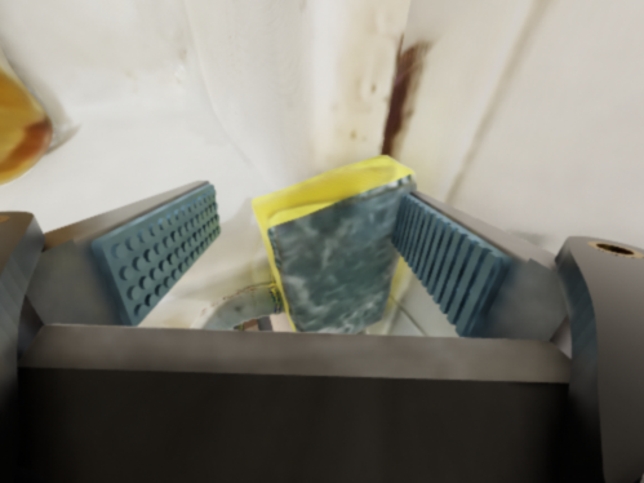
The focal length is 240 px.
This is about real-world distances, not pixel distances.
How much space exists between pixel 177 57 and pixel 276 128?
23.2 cm

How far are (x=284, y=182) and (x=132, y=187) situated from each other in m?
0.131

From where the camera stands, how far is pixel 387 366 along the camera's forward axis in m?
0.022

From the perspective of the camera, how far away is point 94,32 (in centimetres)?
23.0

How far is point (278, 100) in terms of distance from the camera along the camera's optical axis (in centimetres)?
11.6

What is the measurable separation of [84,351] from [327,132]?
0.097 m

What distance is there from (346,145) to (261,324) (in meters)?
0.244

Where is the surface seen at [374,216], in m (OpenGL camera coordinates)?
(0.021, 0.009, -0.102)

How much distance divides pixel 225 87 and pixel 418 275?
20.4 centimetres

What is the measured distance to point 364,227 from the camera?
103mm

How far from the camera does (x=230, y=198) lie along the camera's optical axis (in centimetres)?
17.1

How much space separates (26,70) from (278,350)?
14.24 inches

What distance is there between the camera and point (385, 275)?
13.7cm

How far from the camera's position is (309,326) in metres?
0.133

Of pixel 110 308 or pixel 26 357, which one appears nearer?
pixel 26 357

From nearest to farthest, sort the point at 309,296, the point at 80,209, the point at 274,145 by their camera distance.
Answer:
the point at 309,296 < the point at 274,145 < the point at 80,209

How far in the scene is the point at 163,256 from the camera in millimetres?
64

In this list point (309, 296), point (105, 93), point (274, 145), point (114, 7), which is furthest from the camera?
point (105, 93)

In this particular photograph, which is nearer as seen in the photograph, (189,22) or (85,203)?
(85,203)

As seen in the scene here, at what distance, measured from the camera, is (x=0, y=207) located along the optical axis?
0.164 m

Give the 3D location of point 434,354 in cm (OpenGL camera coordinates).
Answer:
(1.1, -1.2, -2.4)

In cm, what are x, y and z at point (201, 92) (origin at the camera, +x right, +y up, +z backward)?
(-13.7, 16.5, -28.2)

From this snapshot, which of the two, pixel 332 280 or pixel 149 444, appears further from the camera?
pixel 332 280
